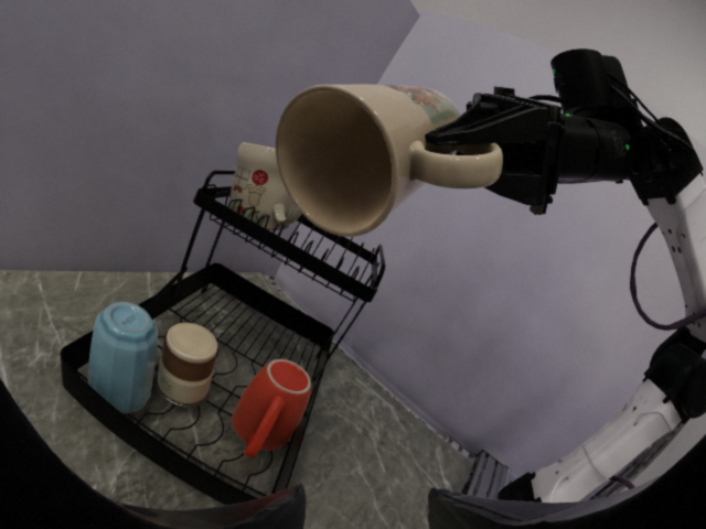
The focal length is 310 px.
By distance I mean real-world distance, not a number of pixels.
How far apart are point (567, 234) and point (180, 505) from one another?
2.430 feet

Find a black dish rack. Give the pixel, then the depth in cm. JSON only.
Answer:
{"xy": [214, 276], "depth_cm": 60.6}

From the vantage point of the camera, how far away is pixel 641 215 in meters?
0.426

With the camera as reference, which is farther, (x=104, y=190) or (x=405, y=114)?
(x=104, y=190)

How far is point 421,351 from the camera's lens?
2.225 ft

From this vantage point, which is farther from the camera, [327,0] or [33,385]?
[327,0]

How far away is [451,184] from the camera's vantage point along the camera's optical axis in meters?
0.148

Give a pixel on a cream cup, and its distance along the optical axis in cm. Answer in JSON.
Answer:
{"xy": [193, 363], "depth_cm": 30.5}

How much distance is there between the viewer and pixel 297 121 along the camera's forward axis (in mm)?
187

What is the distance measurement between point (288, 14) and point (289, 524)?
67.8cm

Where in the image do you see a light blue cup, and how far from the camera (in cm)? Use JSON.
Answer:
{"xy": [111, 368], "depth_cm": 23.2}

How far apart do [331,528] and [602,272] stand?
2.060 feet

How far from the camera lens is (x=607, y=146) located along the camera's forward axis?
18.3cm

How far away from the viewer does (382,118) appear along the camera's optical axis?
0.458ft

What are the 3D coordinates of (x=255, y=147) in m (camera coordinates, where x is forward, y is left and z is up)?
(0.383, 0.130, 0.156)

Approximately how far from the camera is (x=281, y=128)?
0.182 m

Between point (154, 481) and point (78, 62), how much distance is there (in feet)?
1.807

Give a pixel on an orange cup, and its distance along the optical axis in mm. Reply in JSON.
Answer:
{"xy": [277, 384], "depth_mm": 314}

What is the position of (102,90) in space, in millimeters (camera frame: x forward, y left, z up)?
(308, 374, 259)

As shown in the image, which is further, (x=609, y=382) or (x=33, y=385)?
(x=609, y=382)

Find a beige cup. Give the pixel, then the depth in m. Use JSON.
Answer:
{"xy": [338, 177], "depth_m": 0.231}

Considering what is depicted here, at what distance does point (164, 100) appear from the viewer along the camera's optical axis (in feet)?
1.310
